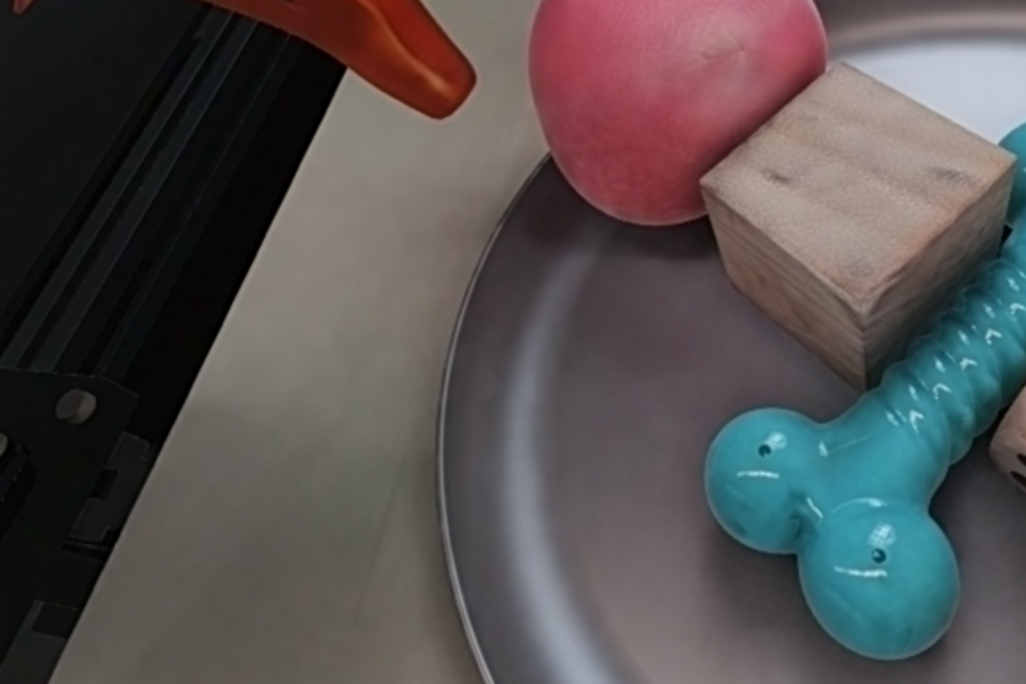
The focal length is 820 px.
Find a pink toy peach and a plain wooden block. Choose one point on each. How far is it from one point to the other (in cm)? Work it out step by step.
Pink toy peach: pixel (642, 25), depth ~ 18.6 cm
Plain wooden block: pixel (835, 257), depth ~ 16.7 cm
Difference across the image ~ 6.6 cm
Depth difference = 18.6 - 16.7 = 1.9 cm
Straight-line distance = sqrt(difference across the image**2 + depth difference**2) = sqrt(6.6**2 + 1.9**2) = 6.9 cm
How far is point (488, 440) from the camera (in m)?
0.215
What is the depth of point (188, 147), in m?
0.362
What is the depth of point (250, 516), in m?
0.231
